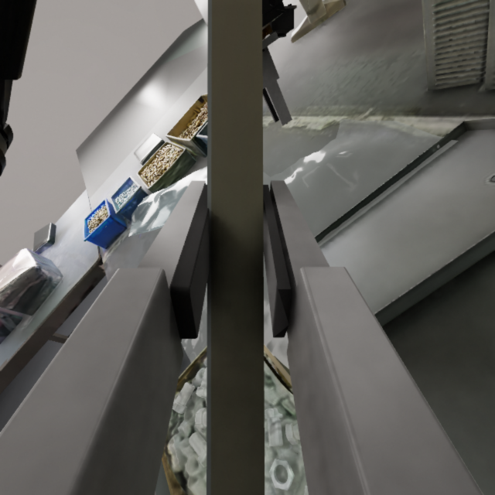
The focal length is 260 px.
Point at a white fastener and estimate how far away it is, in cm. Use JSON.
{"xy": [179, 404], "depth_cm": 25.0}
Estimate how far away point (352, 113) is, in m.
0.417
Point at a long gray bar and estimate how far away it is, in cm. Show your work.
Location: (231, 86)
Opposite edges: (209, 247), (263, 247)
Apparent span = 263 − 209 = 54 px
Real span ≈ 1.3 cm
Depth = focal length × real span / apparent span = 260 × 1.3 / 54 = 6.3 cm
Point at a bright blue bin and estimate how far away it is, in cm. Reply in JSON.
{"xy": [101, 238], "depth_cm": 68.9}
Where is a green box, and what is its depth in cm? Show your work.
Location: (177, 165)
Opposite edges: (146, 187), (185, 148)
Apparent span = √((185 − 146)² + (187 − 148)²) = 55 px
Real span ≈ 14.2 cm
Depth = focal length × real span / apparent span = 260 × 14.2 / 55 = 67.1 cm
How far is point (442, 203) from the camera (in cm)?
23.1
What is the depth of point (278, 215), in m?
0.061
